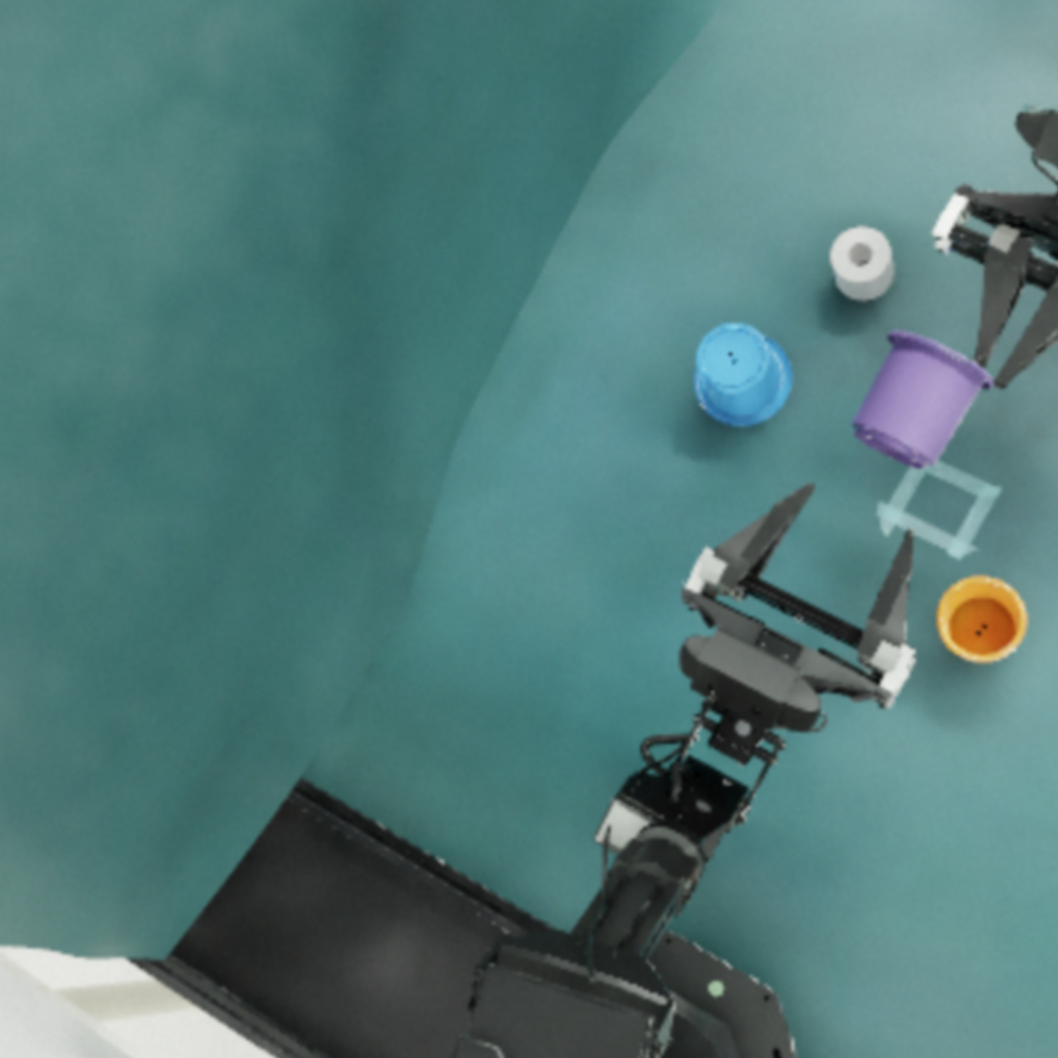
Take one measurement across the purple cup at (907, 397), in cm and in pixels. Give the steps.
Physical span ≈ 6.1 cm
Endpoints: (874, 380), (959, 423)
Apparent span = √((959 - 874)² + (423 - 380)²) = 95 px
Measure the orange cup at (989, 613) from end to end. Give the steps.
Physical span ≈ 6.0 cm
Endpoints: (942, 638), (1021, 598)
Apparent span = √((1021 - 942)² + (638 - 598)²) = 89 px
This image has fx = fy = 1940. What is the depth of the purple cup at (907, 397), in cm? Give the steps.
Depth = focal length × physical span / apparent span = 1940 × 6.1 / 95 = 124.6 cm
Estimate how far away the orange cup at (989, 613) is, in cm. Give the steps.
Depth = focal length × physical span / apparent span = 1940 × 6.0 / 89 = 130.8 cm
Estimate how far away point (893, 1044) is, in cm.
138.3
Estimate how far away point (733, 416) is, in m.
1.508
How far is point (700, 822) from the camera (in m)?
1.204
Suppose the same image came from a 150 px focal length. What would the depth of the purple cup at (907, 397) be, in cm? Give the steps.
Depth = focal length × physical span / apparent span = 150 × 6.1 / 95 = 9.6 cm
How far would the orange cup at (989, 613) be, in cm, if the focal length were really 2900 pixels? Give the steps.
Depth = focal length × physical span / apparent span = 2900 × 6.0 / 89 = 195.5 cm
